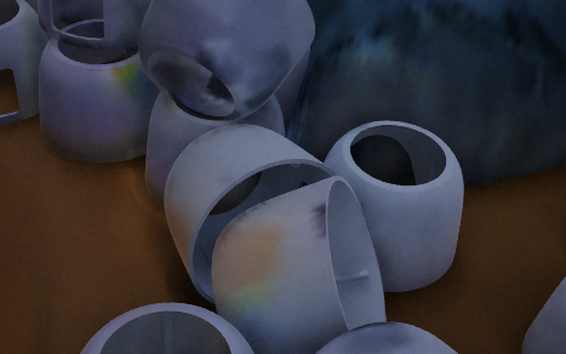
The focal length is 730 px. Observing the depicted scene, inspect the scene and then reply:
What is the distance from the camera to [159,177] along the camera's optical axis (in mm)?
323

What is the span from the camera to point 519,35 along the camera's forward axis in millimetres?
332

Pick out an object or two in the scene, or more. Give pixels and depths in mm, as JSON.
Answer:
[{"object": "white housing", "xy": [428, 247], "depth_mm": 291}]

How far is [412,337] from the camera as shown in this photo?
0.212 m

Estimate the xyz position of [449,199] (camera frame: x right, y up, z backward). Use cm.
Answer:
(6.5, -0.9, -28.6)

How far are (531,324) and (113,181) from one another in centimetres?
19.3

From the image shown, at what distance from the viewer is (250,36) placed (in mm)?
275

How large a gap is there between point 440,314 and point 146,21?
0.165m

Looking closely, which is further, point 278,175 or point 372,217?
point 278,175

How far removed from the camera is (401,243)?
28.6 centimetres

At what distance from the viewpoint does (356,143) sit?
1.062 feet

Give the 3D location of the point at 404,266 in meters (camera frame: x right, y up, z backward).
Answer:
(0.049, -0.036, -0.293)

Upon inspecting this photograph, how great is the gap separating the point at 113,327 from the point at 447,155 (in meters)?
0.151

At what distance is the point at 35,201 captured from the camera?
1.071ft

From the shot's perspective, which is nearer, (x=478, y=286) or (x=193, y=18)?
(x=193, y=18)

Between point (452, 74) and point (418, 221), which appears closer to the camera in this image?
point (418, 221)

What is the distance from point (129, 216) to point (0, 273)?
0.191 feet

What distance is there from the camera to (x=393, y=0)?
0.318 meters
